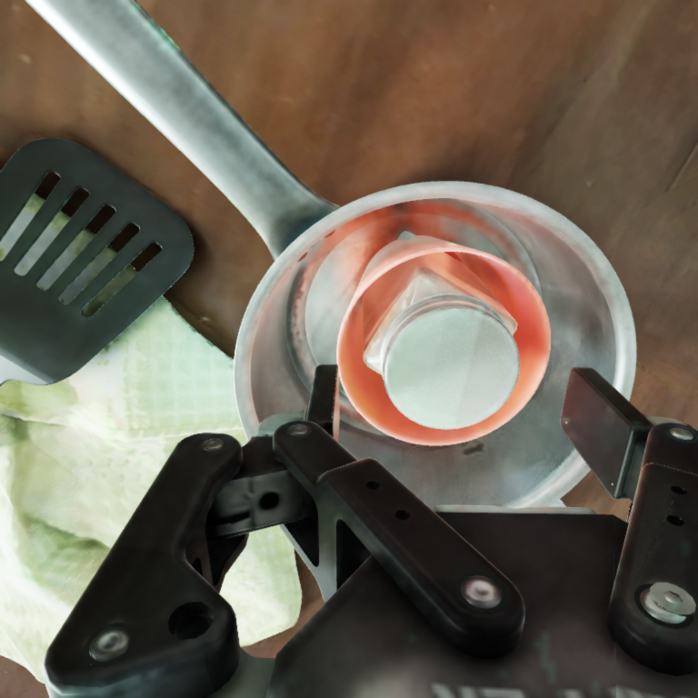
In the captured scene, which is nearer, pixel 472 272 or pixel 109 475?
pixel 472 272

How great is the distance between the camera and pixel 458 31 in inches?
8.95

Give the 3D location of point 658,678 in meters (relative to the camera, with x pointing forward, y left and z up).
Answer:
(0.067, -0.040, -0.042)

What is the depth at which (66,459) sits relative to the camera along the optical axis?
287mm

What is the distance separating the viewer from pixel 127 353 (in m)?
0.25

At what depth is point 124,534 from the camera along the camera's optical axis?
0.09 meters

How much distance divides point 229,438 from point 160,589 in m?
0.04

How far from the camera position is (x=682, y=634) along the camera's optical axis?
0.07 m

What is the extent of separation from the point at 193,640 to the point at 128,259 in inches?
8.23

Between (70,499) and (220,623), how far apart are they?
0.852 ft

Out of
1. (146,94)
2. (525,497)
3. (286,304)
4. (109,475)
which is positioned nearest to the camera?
(146,94)

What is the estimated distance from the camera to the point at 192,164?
0.25 m

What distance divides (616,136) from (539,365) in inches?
5.11

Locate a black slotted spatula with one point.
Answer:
(28, 315)

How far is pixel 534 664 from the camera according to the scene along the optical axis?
68 mm

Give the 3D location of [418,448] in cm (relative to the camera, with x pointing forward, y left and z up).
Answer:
(28.2, -3.8, -5.4)

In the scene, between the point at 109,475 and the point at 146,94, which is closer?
the point at 146,94

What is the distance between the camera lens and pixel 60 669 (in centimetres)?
6.6
